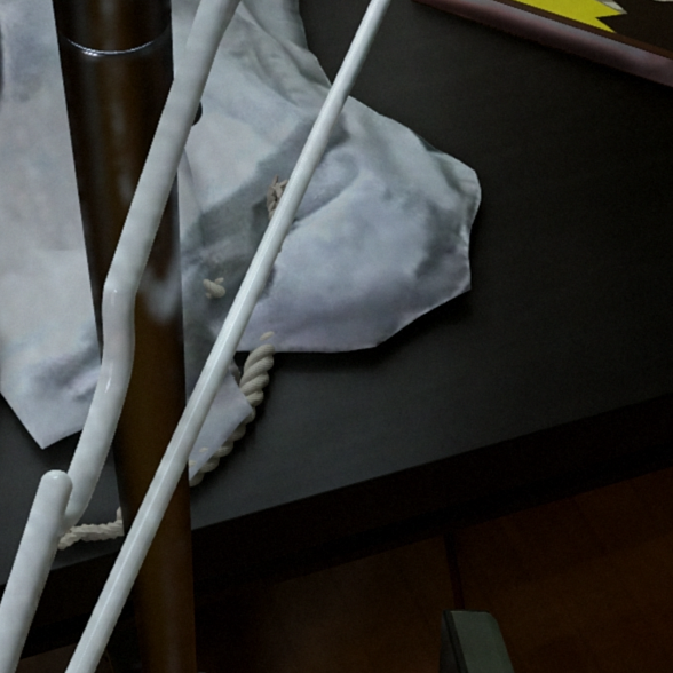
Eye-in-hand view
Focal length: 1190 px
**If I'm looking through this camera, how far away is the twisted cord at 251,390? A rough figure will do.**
54cm

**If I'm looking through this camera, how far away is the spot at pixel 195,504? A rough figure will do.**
52cm

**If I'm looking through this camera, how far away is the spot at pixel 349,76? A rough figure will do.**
40cm

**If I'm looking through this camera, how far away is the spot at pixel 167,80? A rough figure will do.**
27cm

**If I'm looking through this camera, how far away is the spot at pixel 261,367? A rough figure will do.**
55cm

